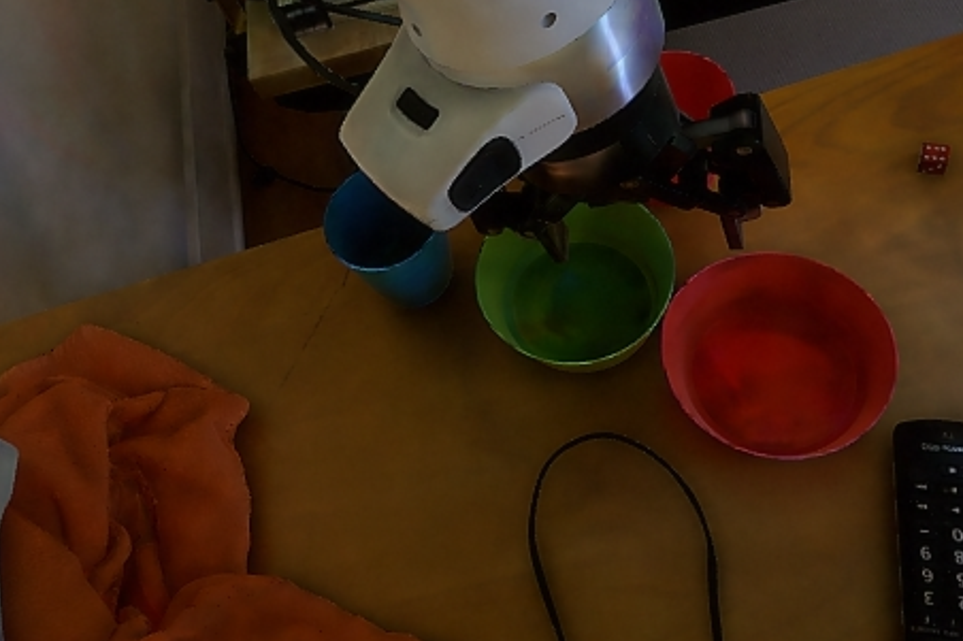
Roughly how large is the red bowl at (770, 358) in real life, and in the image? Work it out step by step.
Actual span ≈ 11.4 cm
Edges: (746, 451), (810, 259)
Span in pixels = sqrt((810 - 746)^2 + (451 - 259)^2) = 202 px
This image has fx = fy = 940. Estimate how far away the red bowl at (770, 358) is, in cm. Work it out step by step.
Depth = focal length * actual span / span in pixels = 940 * 11.4 / 202 = 53.0 cm
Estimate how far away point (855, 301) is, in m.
0.520
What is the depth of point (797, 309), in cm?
55.9
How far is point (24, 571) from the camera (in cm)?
49.0
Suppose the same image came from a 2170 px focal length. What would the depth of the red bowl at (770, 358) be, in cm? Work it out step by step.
Depth = focal length * actual span / span in pixels = 2170 * 11.4 / 202 = 122.5 cm
